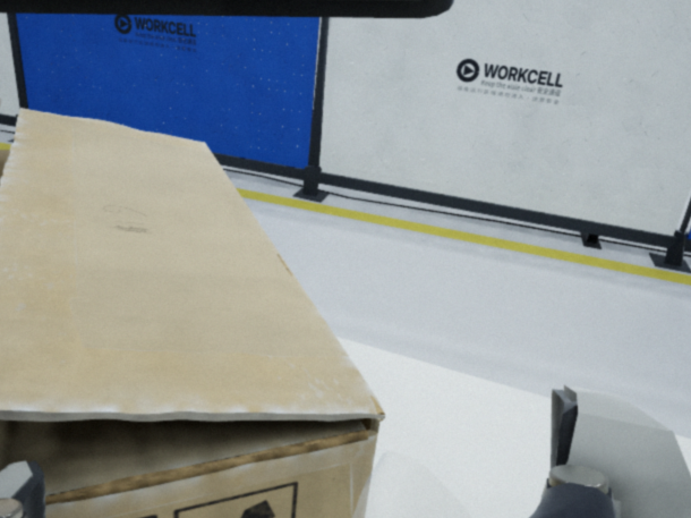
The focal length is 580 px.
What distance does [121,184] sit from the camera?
298 mm

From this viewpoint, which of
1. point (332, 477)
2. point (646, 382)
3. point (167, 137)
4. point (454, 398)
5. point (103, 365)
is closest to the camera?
point (103, 365)

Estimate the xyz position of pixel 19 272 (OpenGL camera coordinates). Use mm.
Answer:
(-105, -4, -188)

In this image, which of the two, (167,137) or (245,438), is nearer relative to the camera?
(245,438)

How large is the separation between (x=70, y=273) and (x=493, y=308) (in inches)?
68.01

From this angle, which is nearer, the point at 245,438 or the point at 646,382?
the point at 245,438

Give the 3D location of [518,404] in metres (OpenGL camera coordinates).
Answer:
(0.133, -0.112, -0.449)

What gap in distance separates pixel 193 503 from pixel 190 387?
0.032 m

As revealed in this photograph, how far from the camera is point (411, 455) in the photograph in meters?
0.388

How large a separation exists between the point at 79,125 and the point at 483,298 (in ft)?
5.397

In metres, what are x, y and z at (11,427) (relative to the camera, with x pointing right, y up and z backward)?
(-0.092, -0.047, -0.161)

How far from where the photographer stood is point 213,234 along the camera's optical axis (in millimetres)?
265

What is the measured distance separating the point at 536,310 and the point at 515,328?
0.159 m

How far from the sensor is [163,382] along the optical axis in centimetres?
15.5

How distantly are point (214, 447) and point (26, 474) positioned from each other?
5.3cm

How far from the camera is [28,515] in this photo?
107mm

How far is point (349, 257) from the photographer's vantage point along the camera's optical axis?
2060 millimetres

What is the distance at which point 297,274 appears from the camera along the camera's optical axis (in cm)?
190.1

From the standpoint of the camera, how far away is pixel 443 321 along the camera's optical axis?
1.724m

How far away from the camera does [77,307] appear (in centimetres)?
17.8

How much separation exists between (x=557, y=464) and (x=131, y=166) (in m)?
0.295

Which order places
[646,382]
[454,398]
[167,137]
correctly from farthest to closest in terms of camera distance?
[646,382]
[454,398]
[167,137]

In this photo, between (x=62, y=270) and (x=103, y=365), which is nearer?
(x=103, y=365)
